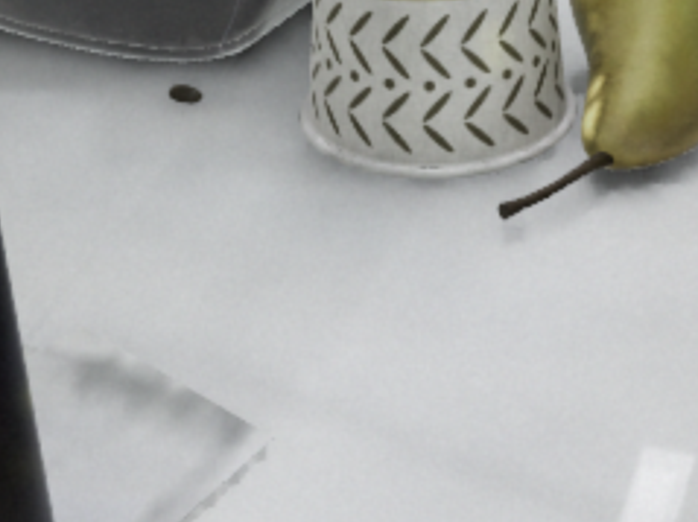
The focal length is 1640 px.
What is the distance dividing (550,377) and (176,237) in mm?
126

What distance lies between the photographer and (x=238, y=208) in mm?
487

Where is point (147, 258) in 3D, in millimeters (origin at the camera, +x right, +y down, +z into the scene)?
(-57, -1, 467)

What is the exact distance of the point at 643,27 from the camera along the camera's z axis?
490 mm

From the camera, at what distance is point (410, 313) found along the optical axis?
1.426ft

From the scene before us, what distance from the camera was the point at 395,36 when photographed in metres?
0.478

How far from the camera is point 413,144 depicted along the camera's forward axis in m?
0.492

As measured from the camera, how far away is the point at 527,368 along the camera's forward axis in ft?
1.346

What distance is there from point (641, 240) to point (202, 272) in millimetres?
123

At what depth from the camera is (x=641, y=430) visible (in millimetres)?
387

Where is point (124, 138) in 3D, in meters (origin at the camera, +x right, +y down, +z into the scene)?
(-0.072, -0.039, 0.529)

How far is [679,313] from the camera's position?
427 mm
